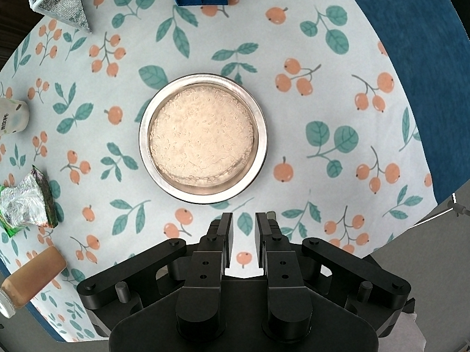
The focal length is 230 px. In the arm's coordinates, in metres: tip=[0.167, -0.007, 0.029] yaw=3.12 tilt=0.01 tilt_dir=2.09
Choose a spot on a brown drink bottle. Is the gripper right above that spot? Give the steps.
Brown drink bottle: at (21, 285)
Going straight down, the gripper lands at: (243, 183)
Gap right in the picture ≈ -0.318 m
Gap up in the picture ≈ -0.129 m
Picture right, in the arm's axes = (cos(yaw), sin(yaw)) = (cos(3.12), sin(3.12)) = (-1.000, 0.022)
Picture up, in the arm's axes = (-sin(yaw), cos(yaw)) = (-0.022, -1.000)
Move = gap right × picture right + gap up × picture up = -0.318 × (-1.000, 0.022) + (-0.129) × (-0.022, -1.000) = (0.321, 0.122) m
Goal = tip + move = (0.167, -0.007) + (0.321, 0.122) = (0.488, 0.115) m
Length of the move = √(0.321² + 0.122²) = 0.343 m
Lined up (within 0.02 m)? 0.343 ≥ 0.02, so no
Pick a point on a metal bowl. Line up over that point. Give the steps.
Metal bowl: at (215, 195)
Going straight down, the gripper lands at: (243, 183)
Gap right in the picture ≈ -0.030 m
Gap up in the picture ≈ -0.003 m
Picture right, in the arm's axes = (cos(yaw), sin(yaw)) = (cos(3.12), sin(3.12)) = (-1.000, 0.022)
Picture up, in the arm's axes = (-sin(yaw), cos(yaw)) = (-0.022, -1.000)
Move = gap right × picture right + gap up × picture up = -0.030 × (-1.000, 0.022) + (-0.003) × (-0.022, -1.000) = (0.030, 0.002) m
Goal = tip + move = (0.167, -0.007) + (0.030, 0.002) = (0.197, -0.005) m
Length of the move = √(0.030² + 0.002²) = 0.030 m
Lined up before the move (within 0.02 m)? 0.030 ≥ 0.02, so no
